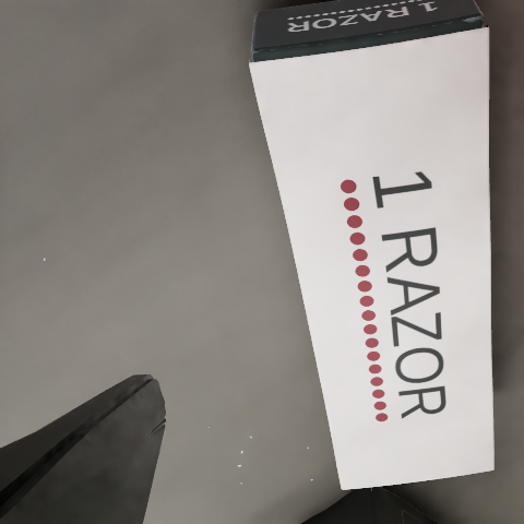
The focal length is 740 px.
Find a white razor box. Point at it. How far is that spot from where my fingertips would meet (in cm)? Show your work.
Where the fingertips would meet: at (362, 370), depth ≈ 14.3 cm
White razor box: at (384, 151), depth ≈ 19.1 cm
Forward = object depth − fingertip depth = 19.1 − 14.3 = 4.8 cm
Right of the fingertips ≈ 0.7 cm
Down from the fingertips ≈ -5.0 cm
Distance = √(forward² + right² + down²) = √(4.8² + 0.7² + (-5.0)²) = 7.0 cm
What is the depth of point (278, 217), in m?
0.243
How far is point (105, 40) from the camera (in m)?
0.205
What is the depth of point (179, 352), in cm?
27.4
